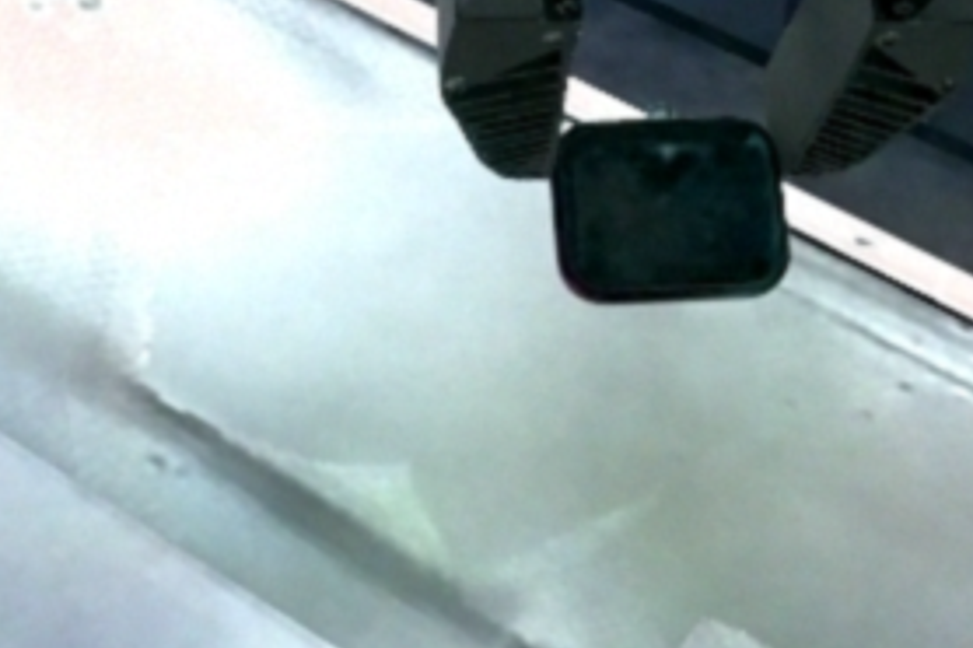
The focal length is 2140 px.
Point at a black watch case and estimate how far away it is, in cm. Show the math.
Location: (624, 229)
Opposite edges: (553, 210), (783, 198)
Apparent size = sqrt((783 - 553)^2 + (210 - 198)^2) = 230 px
Real size: about 4.6 cm
Depth = focal length * real size / apparent size = 2140 * 4.6 / 230 = 42.8 cm
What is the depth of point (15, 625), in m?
0.444
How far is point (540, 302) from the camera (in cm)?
51.5
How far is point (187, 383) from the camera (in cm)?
51.0
